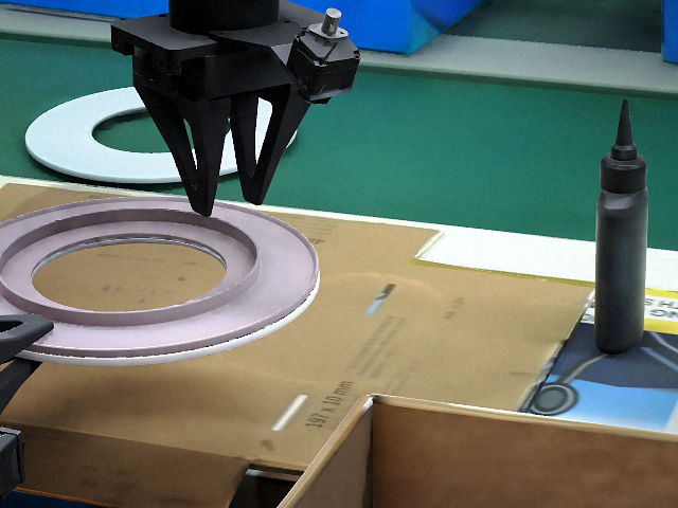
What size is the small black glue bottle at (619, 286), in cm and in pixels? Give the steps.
Real size ≈ 9.6 cm
Opposite edges: (617, 354), (622, 193)
Size in pixels = √((622 - 617)² + (354 - 193)²) = 161 px
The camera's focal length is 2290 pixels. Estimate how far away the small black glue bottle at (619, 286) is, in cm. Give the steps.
Distance from the camera = focal length · real size / size in pixels = 2290 · 9.6 / 161 = 136.5 cm
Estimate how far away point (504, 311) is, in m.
1.359
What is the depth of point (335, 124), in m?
1.693
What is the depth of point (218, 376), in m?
1.289
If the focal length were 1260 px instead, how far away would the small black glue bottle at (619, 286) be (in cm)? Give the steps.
Distance from the camera = focal length · real size / size in pixels = 1260 · 9.6 / 161 = 75.1 cm
